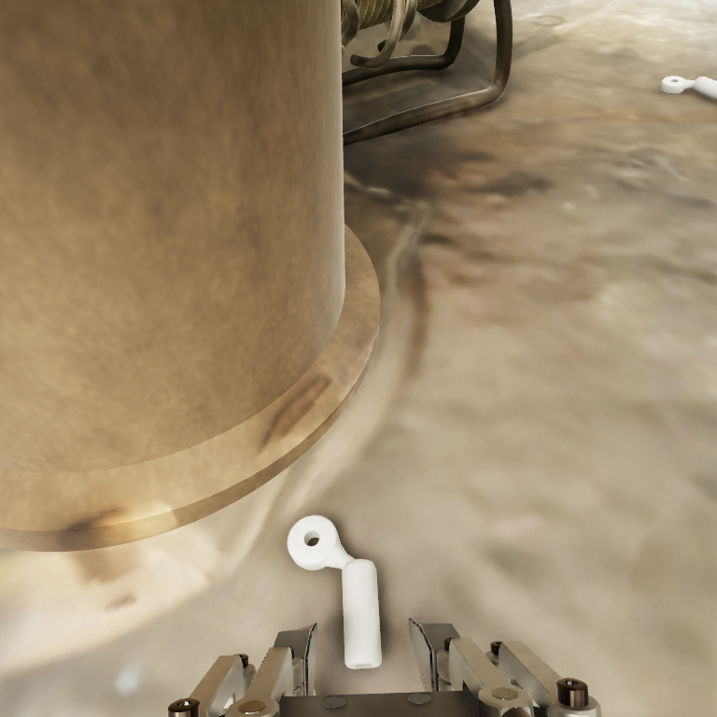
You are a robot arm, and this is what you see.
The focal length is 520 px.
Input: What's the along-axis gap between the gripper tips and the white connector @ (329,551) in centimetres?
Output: 1.2
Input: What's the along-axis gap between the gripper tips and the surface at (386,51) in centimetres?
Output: 15.3
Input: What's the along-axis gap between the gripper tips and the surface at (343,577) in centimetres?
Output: 0.7
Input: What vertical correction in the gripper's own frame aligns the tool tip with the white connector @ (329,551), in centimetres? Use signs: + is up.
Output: 2.8
